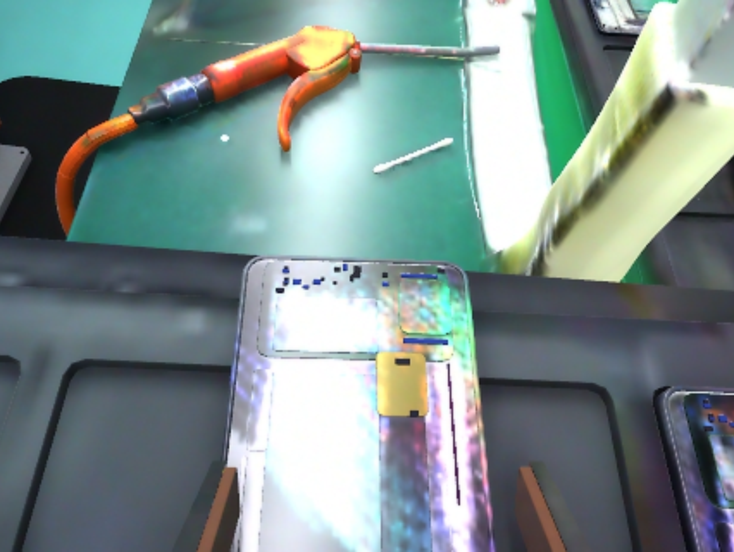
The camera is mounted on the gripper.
how much left or right till im lined up with the orange hose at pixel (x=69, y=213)
(in centimetres) Just the number. Count left as positive.
Answer:
24.5
Distance the end effector must still advance to come level with the orange hose in centimetres? Just the number.
Answer:
35.4
right of the claw: the air blow gun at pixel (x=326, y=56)?
Answer:
Nope
Identify whether the end effector should move up or down in the wrist image to point at pixel (x=483, y=299).
Answer:
up
